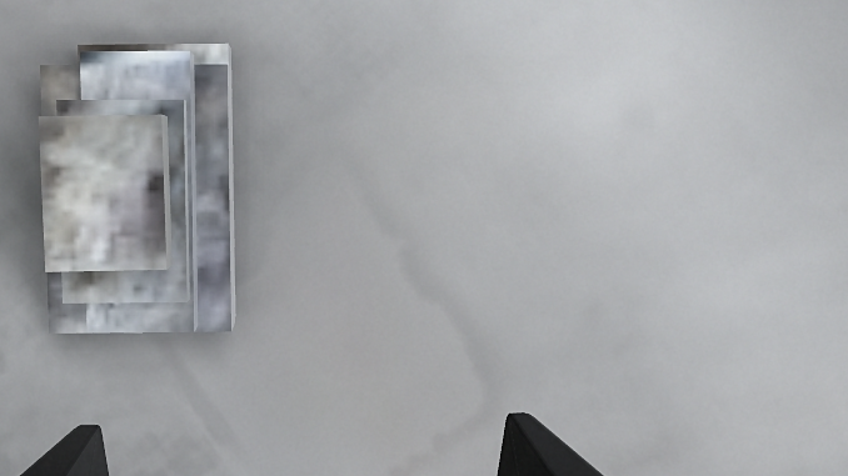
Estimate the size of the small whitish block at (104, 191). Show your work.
Actual size ≈ 3.8 cm
Edges: (102, 115), (108, 270)
Size in the image = √((108 − 102)² + (270 − 115)²) = 155 px
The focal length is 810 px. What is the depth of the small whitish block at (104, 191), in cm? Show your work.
Distance = focal length × actual size / size in the image = 810 × 3.8 / 155 = 19.9 cm
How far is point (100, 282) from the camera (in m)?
0.210
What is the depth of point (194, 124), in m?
0.219
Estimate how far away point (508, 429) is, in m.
0.108
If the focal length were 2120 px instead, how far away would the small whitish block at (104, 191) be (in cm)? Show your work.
Distance = focal length × actual size / size in the image = 2120 × 3.8 / 155 = 52.0 cm
